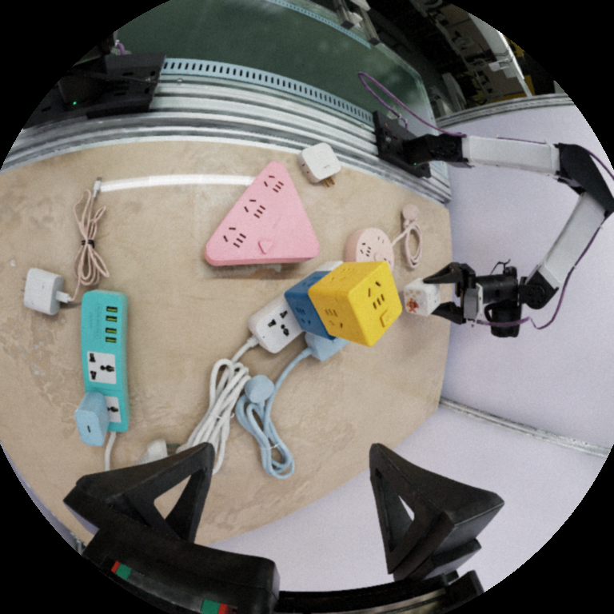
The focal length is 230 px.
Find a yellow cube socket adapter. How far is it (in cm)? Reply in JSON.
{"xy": [347, 312], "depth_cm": 19.3}
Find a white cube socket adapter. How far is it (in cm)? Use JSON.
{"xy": [420, 305], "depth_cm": 40.1}
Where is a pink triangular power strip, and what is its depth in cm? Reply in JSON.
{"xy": [284, 225], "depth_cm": 25.9}
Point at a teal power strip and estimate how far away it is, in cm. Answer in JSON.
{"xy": [112, 311], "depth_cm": 17.5}
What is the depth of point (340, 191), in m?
0.350
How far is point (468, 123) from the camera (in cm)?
46.8
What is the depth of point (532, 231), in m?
0.413
